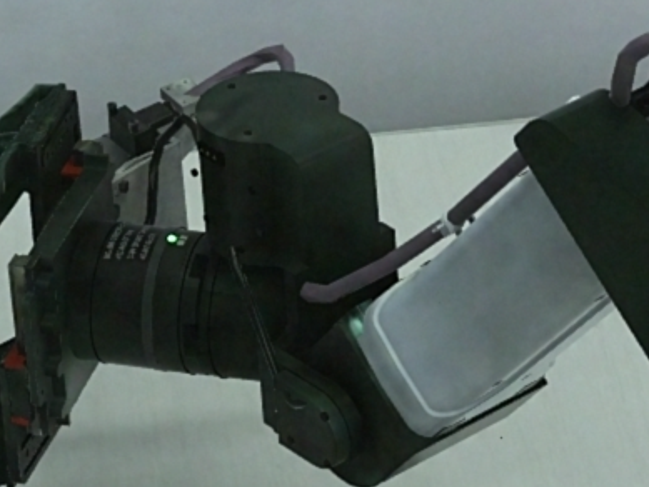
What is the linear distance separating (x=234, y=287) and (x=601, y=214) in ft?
0.920

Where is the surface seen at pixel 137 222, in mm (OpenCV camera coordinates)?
(-76, -9, 1759)

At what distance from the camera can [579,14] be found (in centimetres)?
215.5

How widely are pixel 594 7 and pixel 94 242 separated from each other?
1.729ft

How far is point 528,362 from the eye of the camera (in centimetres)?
155.3

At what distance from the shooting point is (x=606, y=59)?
2172 mm

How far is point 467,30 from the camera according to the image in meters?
2.151

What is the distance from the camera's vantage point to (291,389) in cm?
161.8

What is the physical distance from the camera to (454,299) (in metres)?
1.551

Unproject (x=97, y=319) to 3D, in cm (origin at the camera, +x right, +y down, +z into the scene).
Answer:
(-8.9, 3.0, 168.5)

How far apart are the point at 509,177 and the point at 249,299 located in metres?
0.148

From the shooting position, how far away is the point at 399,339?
62.23 inches

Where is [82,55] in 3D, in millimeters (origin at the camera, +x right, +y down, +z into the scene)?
(-120, -93, 2127)

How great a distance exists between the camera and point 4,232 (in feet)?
6.753

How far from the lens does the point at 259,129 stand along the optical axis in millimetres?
1629
